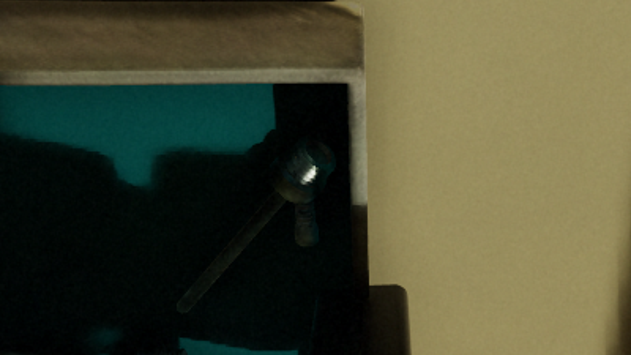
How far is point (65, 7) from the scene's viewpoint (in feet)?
0.48

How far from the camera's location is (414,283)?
0.594ft

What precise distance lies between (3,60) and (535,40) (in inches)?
2.80

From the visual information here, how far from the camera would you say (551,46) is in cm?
15.3

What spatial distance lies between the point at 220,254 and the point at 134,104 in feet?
0.09

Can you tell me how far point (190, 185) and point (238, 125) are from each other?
0.01 meters

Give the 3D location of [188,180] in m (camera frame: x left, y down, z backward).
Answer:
(0.019, 0.000, -0.163)

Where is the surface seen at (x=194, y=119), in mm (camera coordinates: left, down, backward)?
(17, -8, -156)

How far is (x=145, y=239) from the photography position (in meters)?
0.17

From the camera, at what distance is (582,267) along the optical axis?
17.7 centimetres

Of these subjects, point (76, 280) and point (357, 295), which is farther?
point (76, 280)

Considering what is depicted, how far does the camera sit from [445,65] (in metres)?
0.16

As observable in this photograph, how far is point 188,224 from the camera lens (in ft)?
0.55

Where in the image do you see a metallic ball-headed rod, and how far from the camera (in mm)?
(302,188), 152 mm

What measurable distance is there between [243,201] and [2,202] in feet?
0.12

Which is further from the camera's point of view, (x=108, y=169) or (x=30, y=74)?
(x=108, y=169)

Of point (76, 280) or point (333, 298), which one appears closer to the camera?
point (333, 298)

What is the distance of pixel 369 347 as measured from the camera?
0.460ft
